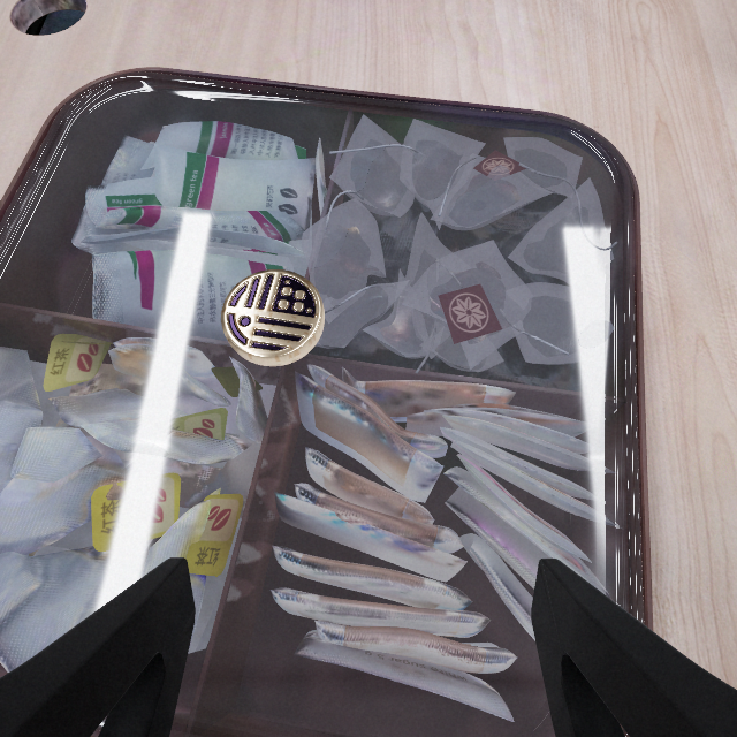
Is the brown tea box at (6, 202) on the left or right of the gripper as seen in the photo? -> Left!
How much farther forward along the gripper's pointing direction is the brown tea box at (6, 202) than the fingertips? -> That'd be 159 millimeters.
Gripper needs to face pixel (38, 75). What's the shift across and up/down? -> Translate 206 millimeters to the left and 106 millimeters up.
Which is closest to the pincers, pixel (243, 313) or pixel (251, 82)? -> Pretty sure it's pixel (243, 313).
